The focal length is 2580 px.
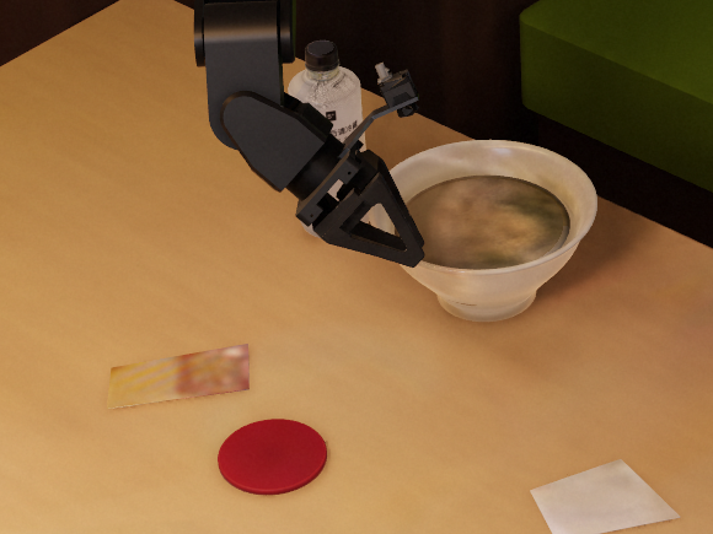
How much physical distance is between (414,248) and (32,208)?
51.7 centimetres

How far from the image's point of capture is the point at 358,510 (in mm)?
2061

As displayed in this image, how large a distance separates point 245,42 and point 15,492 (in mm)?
418

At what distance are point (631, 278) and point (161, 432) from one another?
1.455ft

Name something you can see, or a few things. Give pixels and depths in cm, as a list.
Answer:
- white paper [600,492]: 205.5 cm
- white bowl [487,197]: 226.3 cm
- yellow reddish rectangular card [203,382]: 219.9 cm
- red round coaster [259,462]: 210.7 cm

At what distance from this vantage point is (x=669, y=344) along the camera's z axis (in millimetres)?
2203

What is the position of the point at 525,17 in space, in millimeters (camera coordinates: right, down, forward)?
(209, -309, 3195)

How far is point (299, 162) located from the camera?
79.66 inches

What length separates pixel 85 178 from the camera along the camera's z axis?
2.461 metres

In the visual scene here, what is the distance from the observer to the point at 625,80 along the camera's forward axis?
10.188 ft

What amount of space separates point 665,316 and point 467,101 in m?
1.057

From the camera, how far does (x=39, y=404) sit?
219.4 cm

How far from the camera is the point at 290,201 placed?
2.408 metres

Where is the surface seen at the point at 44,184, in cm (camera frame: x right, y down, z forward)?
(-29.6, -7.8, 245.7)

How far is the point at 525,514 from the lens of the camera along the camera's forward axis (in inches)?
80.47

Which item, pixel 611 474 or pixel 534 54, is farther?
pixel 534 54

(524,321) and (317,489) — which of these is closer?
(317,489)

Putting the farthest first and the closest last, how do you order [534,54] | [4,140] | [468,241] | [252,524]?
[534,54] > [4,140] > [468,241] > [252,524]
